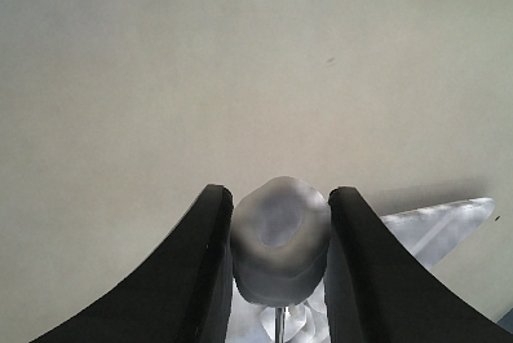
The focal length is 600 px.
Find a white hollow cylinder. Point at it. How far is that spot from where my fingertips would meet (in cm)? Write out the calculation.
Where the fingertips would meet: at (279, 224), depth ≈ 12.2 cm
White hollow cylinder: at (293, 246), depth ≈ 10.0 cm
Ahead = object depth - fingertip depth = 10.0 - 12.2 = -2.2 cm
Right of the fingertips ≈ 0.1 cm
Down from the fingertips ≈ 0.1 cm
Total distance = √(ahead² + right² + down²) = √((-2.2)² + 0.1² + 0.1²) = 2.2 cm
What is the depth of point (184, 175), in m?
0.21
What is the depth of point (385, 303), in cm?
7.5
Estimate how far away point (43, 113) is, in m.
0.16
